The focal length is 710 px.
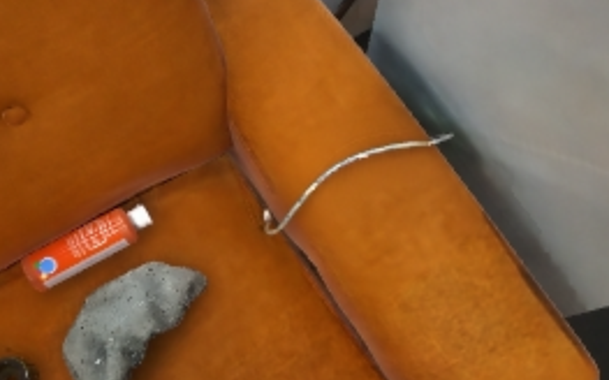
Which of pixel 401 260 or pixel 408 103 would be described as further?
pixel 408 103

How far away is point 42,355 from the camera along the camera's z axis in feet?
2.921

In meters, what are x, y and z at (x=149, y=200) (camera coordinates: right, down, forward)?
(-0.208, 0.015, 0.961)

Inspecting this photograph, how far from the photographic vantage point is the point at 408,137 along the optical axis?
82.0cm

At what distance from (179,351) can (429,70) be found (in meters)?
0.467

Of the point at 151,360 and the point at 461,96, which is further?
the point at 151,360

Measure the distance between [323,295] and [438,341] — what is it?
206mm

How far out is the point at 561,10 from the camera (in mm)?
584

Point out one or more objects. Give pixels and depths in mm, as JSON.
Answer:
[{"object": "orange bottle", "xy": [56, 256], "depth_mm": 884}]

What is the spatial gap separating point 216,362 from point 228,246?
0.152 meters

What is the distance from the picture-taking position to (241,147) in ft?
2.987

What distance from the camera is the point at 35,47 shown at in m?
0.710

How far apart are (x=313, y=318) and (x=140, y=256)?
0.241 metres

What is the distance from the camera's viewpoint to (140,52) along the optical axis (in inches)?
29.94

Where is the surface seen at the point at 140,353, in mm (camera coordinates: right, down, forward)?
(-197, 197, 845)

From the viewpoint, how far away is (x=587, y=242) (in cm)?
75.7

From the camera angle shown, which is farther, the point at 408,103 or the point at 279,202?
the point at 408,103

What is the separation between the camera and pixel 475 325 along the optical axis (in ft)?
2.502
